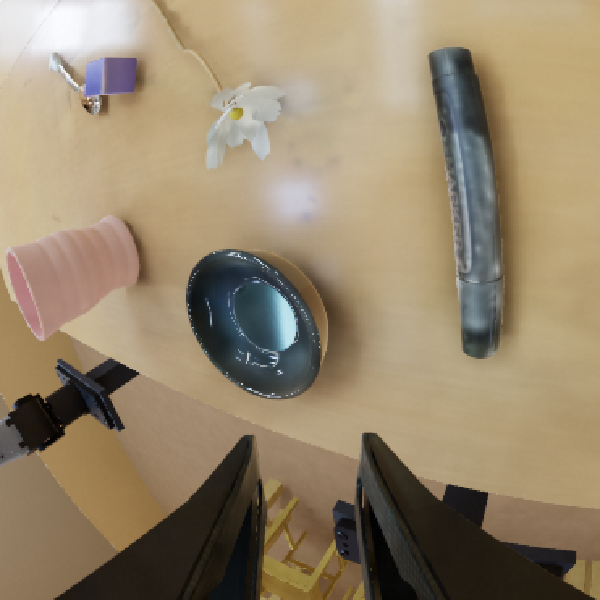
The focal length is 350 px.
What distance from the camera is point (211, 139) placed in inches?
6.47

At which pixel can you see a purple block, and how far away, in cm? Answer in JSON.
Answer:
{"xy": [114, 71], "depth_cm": 18.3}

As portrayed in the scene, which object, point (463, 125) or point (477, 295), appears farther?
point (477, 295)

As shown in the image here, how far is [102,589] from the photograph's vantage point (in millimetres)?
30

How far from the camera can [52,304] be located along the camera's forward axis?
205 millimetres

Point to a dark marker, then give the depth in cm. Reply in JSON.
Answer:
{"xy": [471, 207], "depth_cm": 11.6}

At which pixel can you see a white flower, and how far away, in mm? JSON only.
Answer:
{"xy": [240, 112], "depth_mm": 154}

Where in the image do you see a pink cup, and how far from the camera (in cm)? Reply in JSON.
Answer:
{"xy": [67, 275], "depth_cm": 21.4}

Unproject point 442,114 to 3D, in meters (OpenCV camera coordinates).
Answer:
(0.052, -0.070, 0.110)

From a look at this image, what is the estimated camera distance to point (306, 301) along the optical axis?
160mm

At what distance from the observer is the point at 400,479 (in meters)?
0.063

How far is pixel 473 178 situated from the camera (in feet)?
0.366

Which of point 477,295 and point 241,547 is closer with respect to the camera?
point 241,547

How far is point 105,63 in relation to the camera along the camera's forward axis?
17.4 cm

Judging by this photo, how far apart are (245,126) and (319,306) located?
0.102 m

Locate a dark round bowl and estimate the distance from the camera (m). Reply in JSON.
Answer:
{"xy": [266, 296], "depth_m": 0.193}

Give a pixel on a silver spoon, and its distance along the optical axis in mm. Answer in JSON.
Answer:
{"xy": [92, 107], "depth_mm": 234}

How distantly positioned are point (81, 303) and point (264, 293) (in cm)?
15.2

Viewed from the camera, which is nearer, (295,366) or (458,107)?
(458,107)

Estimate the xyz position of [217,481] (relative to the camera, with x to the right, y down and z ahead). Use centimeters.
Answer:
(-1.7, 3.7, 6.4)

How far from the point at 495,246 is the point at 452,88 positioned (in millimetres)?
62

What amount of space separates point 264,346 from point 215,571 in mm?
169

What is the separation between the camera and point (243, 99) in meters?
0.150
